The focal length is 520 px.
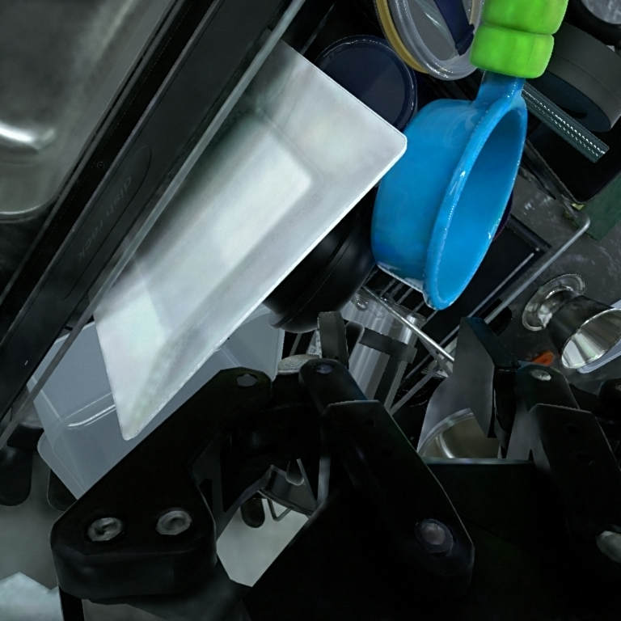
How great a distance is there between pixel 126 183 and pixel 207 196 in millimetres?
53

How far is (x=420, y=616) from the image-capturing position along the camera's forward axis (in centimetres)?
6.8

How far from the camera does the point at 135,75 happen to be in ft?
1.19

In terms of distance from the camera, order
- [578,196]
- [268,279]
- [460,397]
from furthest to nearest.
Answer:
1. [578,196]
2. [460,397]
3. [268,279]

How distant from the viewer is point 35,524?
38.8 cm

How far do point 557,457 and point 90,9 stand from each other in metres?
0.53

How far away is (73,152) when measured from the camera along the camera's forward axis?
1.480 feet

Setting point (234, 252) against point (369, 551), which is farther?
point (234, 252)

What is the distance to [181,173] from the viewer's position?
10.12 inches

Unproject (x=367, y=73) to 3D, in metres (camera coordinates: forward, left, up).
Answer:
(0.259, -0.028, 0.118)

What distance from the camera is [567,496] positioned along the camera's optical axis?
8.1 centimetres

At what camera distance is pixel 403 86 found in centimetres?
25.9

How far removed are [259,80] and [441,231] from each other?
14.1 cm

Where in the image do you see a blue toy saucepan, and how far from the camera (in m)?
(450, 157), 0.241 m

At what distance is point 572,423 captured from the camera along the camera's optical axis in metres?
0.10

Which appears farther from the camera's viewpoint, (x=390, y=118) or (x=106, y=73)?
(x=106, y=73)

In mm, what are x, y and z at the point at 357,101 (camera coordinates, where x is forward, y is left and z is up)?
(225, -20, 90)

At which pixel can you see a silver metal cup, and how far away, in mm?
(588,324), 732 mm

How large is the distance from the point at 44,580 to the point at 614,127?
1.709ft

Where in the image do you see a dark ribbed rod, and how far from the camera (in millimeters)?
(550, 116), 269 millimeters
